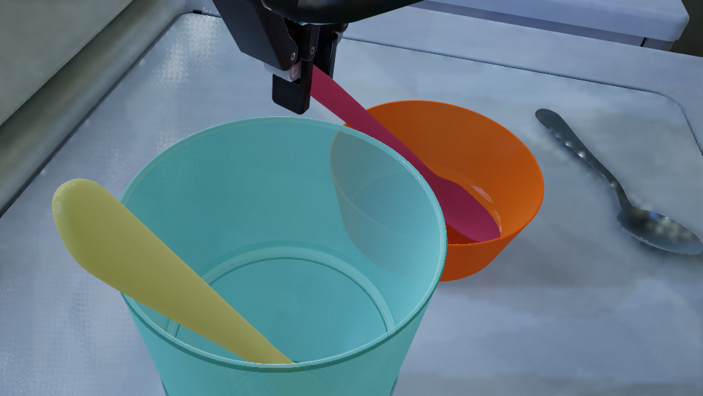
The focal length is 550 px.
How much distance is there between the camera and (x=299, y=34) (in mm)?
269

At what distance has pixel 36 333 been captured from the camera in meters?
0.264

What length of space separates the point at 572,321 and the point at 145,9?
1.369 feet

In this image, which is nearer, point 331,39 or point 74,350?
point 74,350

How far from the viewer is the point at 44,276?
0.286m

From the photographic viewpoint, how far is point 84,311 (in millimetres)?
274

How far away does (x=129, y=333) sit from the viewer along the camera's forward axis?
0.269 meters

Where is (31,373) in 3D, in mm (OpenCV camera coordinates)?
(-146, 80, 250)

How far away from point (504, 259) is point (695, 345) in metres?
0.106

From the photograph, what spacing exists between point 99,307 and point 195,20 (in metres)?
0.295

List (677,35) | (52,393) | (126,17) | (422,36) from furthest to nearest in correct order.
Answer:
(677,35)
(422,36)
(126,17)
(52,393)

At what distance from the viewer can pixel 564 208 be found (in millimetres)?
359

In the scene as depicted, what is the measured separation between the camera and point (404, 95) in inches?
17.03

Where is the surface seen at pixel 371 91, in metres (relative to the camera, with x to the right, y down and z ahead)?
(0.015, -0.084, 0.433)

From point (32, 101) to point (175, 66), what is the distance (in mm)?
105

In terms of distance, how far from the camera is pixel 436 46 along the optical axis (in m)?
0.490

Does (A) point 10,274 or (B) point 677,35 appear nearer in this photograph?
(A) point 10,274

